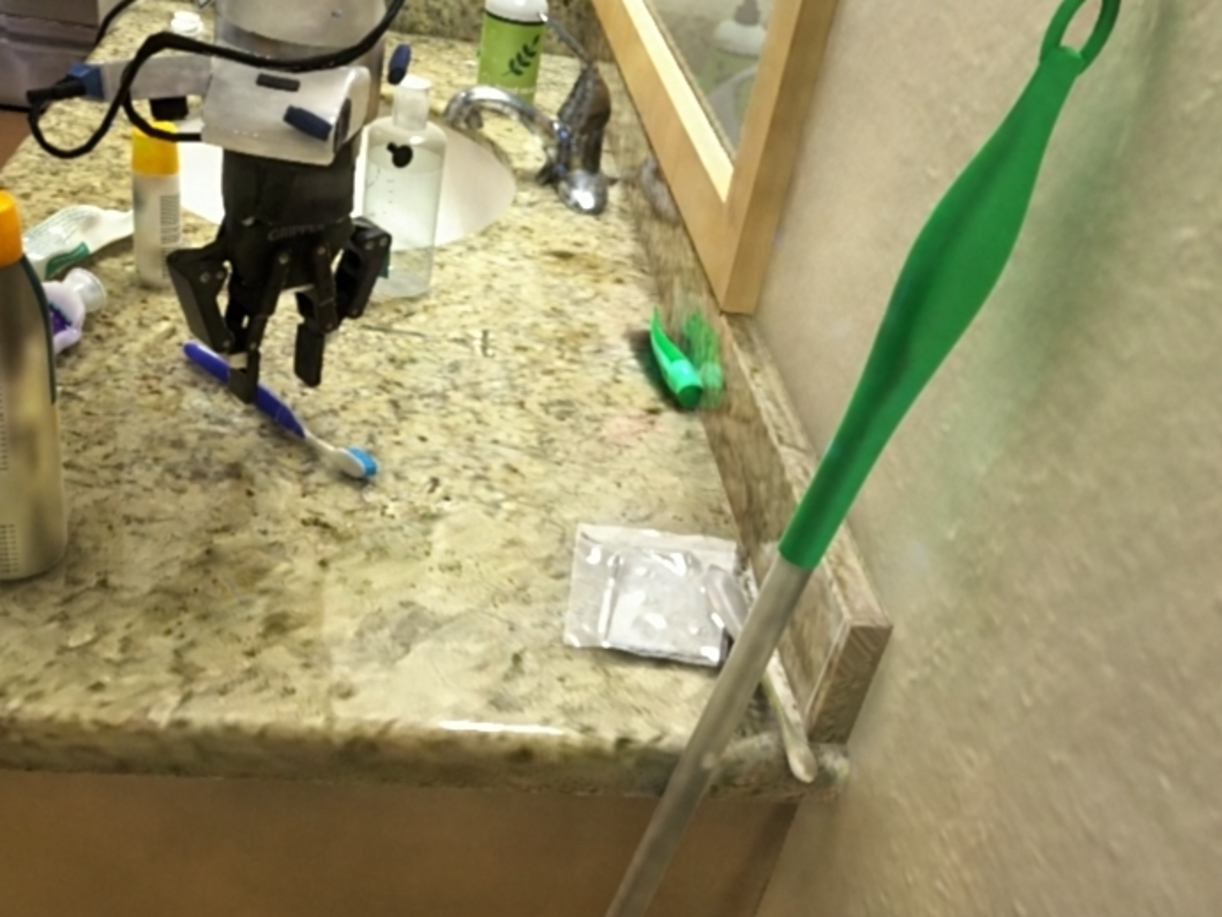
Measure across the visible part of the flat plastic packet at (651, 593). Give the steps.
True size ≈ 7.8 cm
Opposite edges: (570, 583), (707, 600)
Size in the image = √((707 - 570)² + (600 - 583)²) = 138 px
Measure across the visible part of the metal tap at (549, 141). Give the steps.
True size ≈ 15.9 cm
Opposite edges: (470, 85), (607, 182)
Size in the image = √((607 - 470)² + (182 - 85)²) = 168 px
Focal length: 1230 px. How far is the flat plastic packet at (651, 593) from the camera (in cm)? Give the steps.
Distance from the camera = focal length × true size / size in the image = 1230 × 7.8 / 138 = 69.5 cm
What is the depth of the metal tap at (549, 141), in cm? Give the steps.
Distance from the camera = focal length × true size / size in the image = 1230 × 15.9 / 168 = 116.4 cm
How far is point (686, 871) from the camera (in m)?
0.702
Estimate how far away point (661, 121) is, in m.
1.067
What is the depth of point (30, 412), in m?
0.574
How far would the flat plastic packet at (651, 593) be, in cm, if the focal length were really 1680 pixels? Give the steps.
Distance from the camera = focal length × true size / size in the image = 1680 × 7.8 / 138 = 95.0 cm
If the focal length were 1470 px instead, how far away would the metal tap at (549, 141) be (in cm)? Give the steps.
Distance from the camera = focal length × true size / size in the image = 1470 × 15.9 / 168 = 139.1 cm
